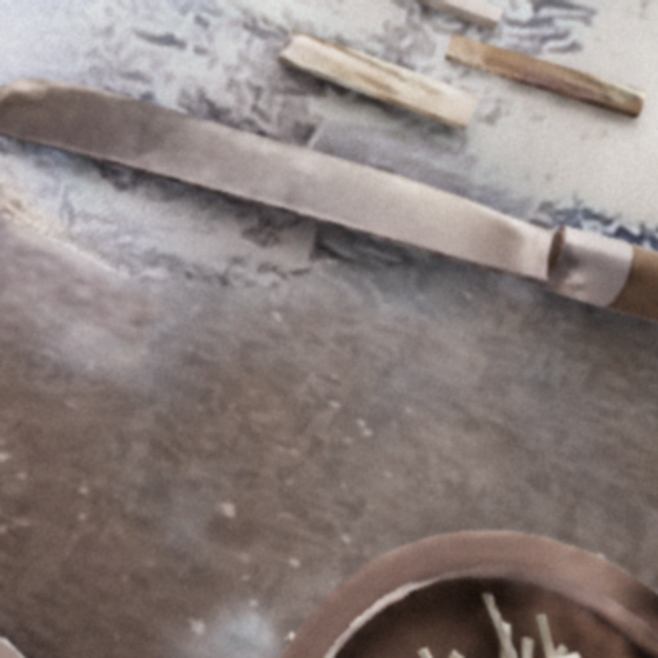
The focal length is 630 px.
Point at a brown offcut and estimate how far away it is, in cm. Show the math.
Location: (607, 96)
Opposite edges: (449, 48), (642, 105)
Size in the image = √((642 - 449)² + (105 - 48)²) = 201 px
Physical size ≈ 11.3 cm
Distance = focal length · physical size / size in the image = 630 · 11.3 / 201 = 35.4 cm
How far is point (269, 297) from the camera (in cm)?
31.1
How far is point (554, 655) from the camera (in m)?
0.098
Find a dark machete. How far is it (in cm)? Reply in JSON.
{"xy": [406, 221], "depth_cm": 31.2}
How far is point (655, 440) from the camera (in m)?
0.295
